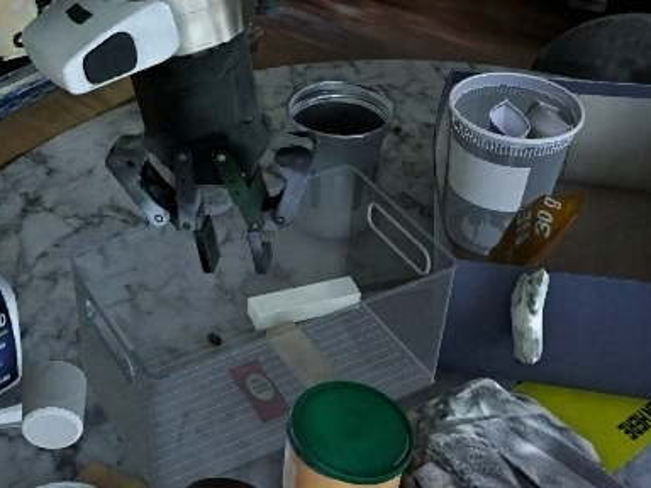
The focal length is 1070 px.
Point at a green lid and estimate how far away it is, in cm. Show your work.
Pixel: (339, 421)
Edge pixels: (292, 432), (413, 432)
Size in pixels = 413 - 292 = 121 px
True size ~ 8.6 cm
Depth = focal length * true size / size in pixels = 1070 * 8.6 / 121 = 76.0 cm
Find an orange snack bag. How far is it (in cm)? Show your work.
Pixel: (531, 221)
Edge pixels: (515, 212), (559, 241)
Size in pixels = sqrt((559 - 515)**2 + (241 - 212)**2) = 53 px
True size ~ 4.3 cm
Depth = focal length * true size / size in pixels = 1070 * 4.3 / 53 = 86.8 cm
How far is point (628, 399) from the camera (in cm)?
85.2
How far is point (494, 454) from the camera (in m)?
0.72
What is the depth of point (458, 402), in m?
0.75
